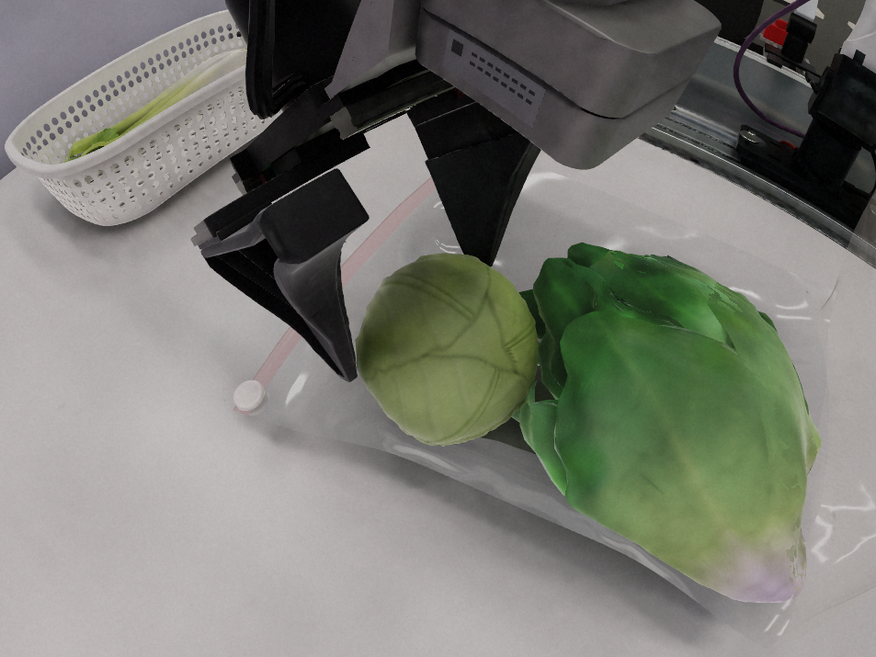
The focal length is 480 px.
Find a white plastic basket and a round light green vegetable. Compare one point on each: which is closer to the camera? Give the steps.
White plastic basket: pixel (161, 121), depth ≈ 30.0 cm
Round light green vegetable: pixel (472, 375), depth ≈ 18.7 cm
Comparison: 18.7 < 30.0
Answer: round light green vegetable
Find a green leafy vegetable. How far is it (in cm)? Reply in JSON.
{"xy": [662, 382], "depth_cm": 15.1}
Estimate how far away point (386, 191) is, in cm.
36.4
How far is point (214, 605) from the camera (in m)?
0.188
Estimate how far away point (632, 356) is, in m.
0.158
